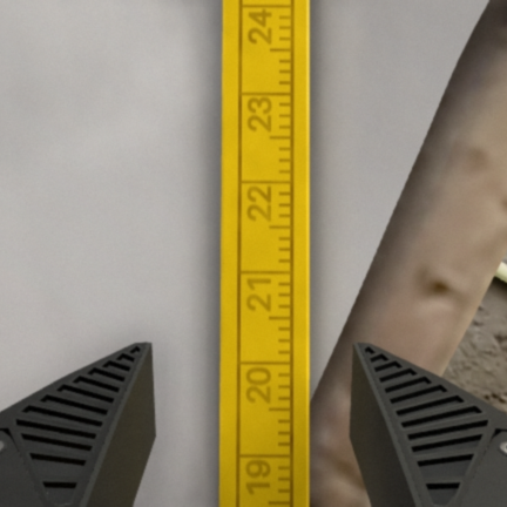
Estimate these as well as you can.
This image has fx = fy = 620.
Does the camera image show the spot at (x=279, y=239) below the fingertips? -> no
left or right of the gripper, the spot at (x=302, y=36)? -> right
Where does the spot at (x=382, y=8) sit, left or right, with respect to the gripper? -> right
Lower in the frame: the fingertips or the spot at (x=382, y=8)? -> the fingertips
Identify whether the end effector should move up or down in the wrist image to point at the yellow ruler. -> up
